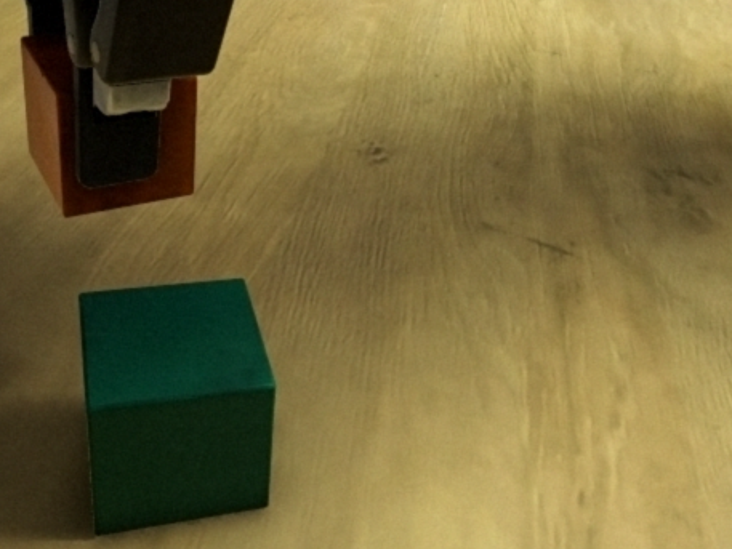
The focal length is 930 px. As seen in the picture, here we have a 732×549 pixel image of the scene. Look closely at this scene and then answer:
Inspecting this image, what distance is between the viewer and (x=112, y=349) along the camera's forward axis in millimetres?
264

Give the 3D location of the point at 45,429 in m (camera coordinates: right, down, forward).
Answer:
(-0.102, 0.049, 0.305)

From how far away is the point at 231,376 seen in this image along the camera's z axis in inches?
10.24

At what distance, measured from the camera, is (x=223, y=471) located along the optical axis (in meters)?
0.27

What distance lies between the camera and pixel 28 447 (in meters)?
0.30

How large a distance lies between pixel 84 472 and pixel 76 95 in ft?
0.39

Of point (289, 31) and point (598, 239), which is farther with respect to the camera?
point (289, 31)

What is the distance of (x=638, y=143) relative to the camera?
52.0 cm

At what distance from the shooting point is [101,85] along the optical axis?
23.0 centimetres

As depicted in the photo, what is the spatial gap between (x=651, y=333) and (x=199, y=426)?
0.20m

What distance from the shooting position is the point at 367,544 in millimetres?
283

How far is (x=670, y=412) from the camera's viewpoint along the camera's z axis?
34.3cm

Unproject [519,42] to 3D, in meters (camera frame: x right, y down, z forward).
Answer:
(0.106, -0.159, 0.626)

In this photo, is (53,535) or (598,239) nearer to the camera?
(53,535)

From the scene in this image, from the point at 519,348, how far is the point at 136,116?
0.18 meters

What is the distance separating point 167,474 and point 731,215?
323mm

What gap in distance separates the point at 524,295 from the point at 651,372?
0.06 m

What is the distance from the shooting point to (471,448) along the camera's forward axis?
318mm

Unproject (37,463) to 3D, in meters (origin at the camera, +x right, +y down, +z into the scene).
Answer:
(-0.100, 0.057, 0.294)

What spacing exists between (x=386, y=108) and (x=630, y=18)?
0.903 feet

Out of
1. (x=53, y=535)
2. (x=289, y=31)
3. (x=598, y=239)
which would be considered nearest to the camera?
(x=53, y=535)

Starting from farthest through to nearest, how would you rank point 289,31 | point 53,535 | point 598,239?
point 289,31 > point 598,239 > point 53,535
